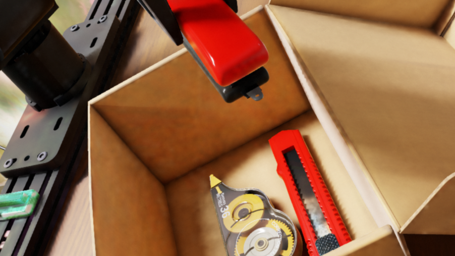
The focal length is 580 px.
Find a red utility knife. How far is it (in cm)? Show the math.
Location: (327, 227)
Endpoints: (290, 198), (324, 182)
Size in the image = √((324 − 290)² + (198 − 182)²) = 38 px
Real size ≈ 2.4 cm
Depth = focal length × real size ÷ size in the image = 580 × 2.4 ÷ 38 = 36.6 cm
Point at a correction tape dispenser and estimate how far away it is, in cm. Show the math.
Location: (256, 231)
Endpoints: (220, 233), (289, 216)
Size in the image = √((289 − 220)² + (233 − 216)²) = 71 px
Real size ≈ 4.7 cm
Depth = focal length × real size ÷ size in the image = 580 × 4.7 ÷ 71 = 38.4 cm
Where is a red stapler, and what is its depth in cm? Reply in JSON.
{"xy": [209, 19], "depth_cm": 24.7}
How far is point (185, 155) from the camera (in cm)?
43.0
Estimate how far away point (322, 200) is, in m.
0.36
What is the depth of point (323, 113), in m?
0.34
